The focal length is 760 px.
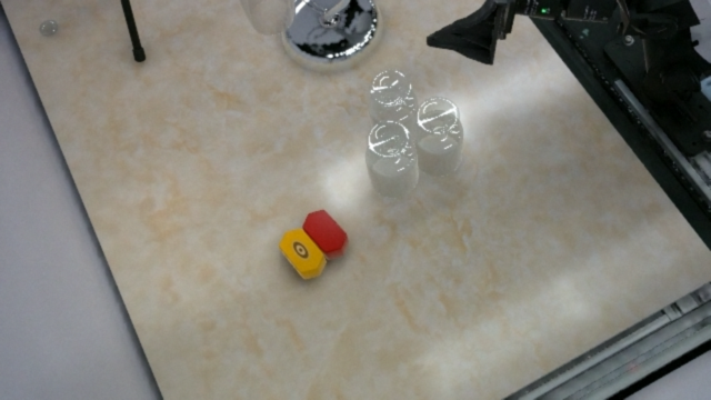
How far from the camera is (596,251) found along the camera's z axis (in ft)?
3.21

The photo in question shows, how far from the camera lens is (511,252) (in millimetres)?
990

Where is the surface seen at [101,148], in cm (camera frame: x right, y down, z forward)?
(-37.3, -7.6, 111.5)

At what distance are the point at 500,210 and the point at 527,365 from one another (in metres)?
0.21

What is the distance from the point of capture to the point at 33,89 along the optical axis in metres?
1.24

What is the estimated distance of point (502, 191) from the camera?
1.02 metres

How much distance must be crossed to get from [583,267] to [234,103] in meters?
0.54

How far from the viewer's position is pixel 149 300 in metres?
1.02

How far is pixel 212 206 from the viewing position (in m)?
1.06

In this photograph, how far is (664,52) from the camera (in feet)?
3.00

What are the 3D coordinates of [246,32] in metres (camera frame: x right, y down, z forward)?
(-0.168, -0.257, 1.167)

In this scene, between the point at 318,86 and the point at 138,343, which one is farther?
the point at 318,86

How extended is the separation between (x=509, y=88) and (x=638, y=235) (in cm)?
27.1

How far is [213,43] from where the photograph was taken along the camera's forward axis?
3.824ft

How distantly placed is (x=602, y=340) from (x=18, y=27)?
1.00 meters

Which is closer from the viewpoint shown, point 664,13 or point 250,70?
point 664,13

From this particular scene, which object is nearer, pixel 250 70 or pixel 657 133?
pixel 657 133

